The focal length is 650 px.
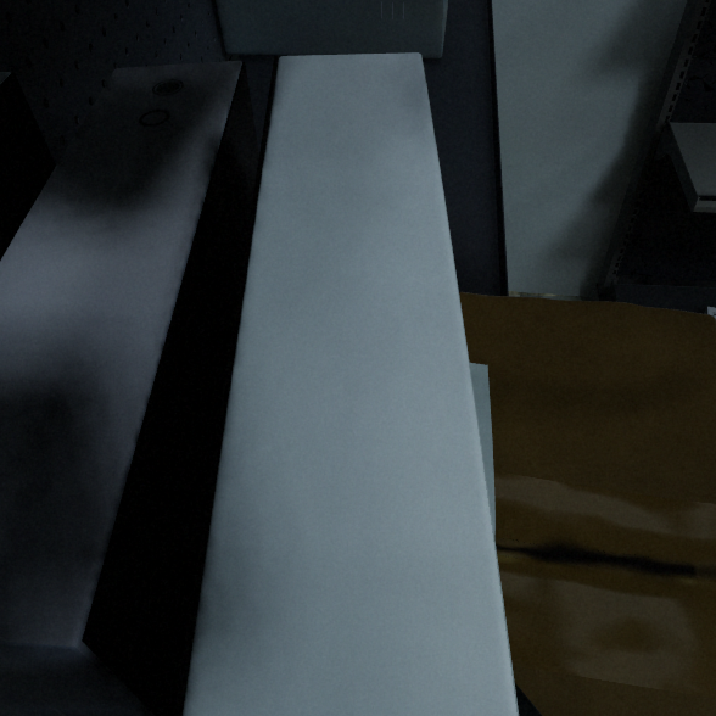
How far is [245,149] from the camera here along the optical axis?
203 mm

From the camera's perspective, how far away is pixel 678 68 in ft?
4.409

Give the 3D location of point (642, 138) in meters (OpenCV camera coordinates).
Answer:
(0.692, -0.534, 1.564)

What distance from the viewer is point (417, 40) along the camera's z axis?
669 mm

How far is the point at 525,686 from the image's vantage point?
17.4 centimetres

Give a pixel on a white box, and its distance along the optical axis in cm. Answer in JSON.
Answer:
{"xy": [303, 542], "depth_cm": 6.9}

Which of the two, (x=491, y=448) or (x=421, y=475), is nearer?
(x=421, y=475)

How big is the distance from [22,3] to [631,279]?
1.771 metres

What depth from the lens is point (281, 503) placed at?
0.236ft

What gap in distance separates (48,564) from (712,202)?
1.392 meters

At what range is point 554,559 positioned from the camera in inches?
7.72

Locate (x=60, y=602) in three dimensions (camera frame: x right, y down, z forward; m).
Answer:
(-0.042, 0.035, 0.092)

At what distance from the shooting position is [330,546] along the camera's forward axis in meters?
0.069

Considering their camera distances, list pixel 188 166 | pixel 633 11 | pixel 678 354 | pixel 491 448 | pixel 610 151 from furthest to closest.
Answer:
pixel 610 151 → pixel 633 11 → pixel 678 354 → pixel 491 448 → pixel 188 166

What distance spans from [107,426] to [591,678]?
144 millimetres

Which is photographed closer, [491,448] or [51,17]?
[491,448]

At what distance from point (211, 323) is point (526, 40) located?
4.918 ft

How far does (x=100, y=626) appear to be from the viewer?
0.094m
